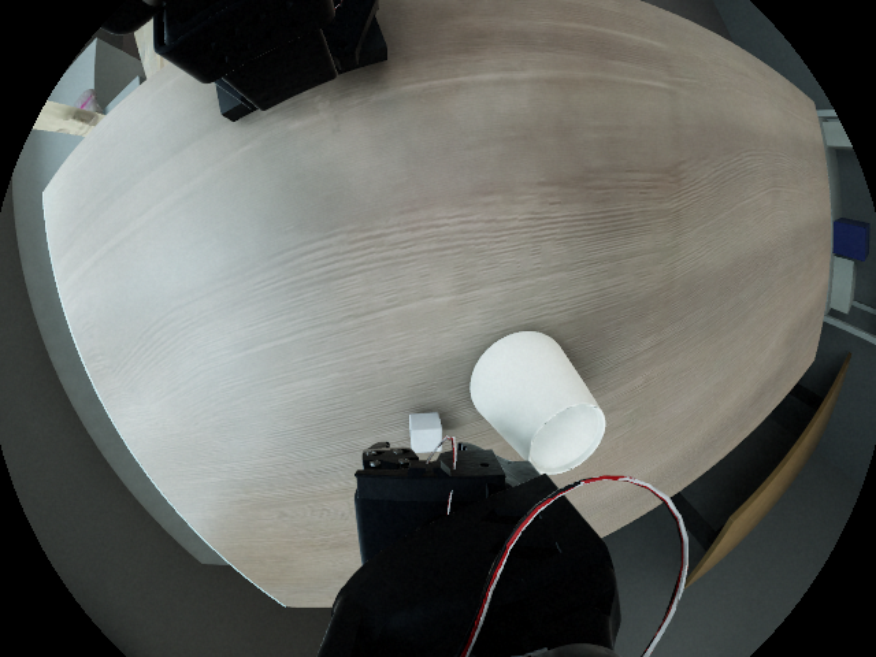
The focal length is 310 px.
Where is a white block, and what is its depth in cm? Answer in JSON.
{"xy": [424, 435], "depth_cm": 18.9}
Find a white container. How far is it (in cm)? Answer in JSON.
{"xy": [550, 401], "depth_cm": 14.1}
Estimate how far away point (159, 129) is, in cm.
11.9
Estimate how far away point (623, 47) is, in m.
0.140
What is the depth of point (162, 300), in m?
0.156
